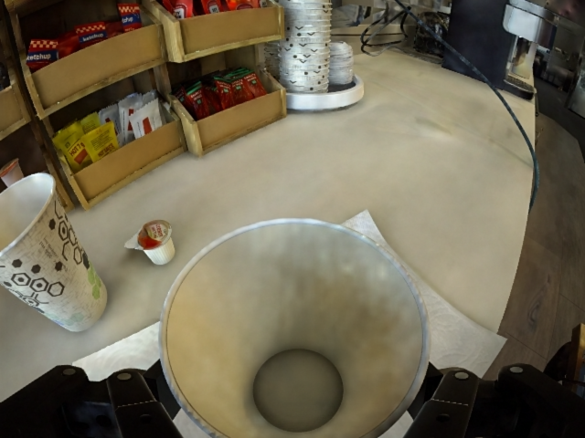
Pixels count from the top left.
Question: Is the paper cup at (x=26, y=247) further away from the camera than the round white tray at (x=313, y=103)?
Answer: No.

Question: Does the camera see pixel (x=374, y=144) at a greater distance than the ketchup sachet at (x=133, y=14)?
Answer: Yes.

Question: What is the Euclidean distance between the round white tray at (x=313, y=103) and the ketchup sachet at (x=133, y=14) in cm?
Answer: 30.3 cm.

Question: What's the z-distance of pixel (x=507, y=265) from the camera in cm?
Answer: 23.0 cm.

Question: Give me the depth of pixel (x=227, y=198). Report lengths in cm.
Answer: 30.3 cm.

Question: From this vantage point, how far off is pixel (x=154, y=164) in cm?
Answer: 34.4 cm.

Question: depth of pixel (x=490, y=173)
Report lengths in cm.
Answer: 34.3 cm.

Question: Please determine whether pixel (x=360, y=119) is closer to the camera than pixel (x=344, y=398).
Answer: No.

